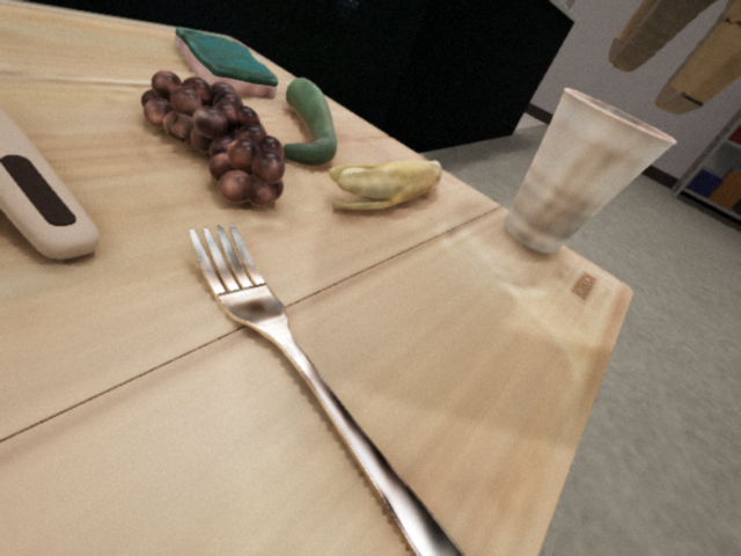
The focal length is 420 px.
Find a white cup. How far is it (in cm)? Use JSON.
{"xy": [616, 154], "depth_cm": 30.7}
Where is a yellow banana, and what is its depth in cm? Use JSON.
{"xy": [412, 181], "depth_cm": 32.9}
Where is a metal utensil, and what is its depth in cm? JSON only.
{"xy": [424, 536], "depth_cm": 14.0}
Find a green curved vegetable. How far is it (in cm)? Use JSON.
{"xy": [305, 99], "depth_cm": 40.0}
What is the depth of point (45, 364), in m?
0.143
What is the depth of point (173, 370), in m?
0.159
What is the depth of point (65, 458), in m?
0.124
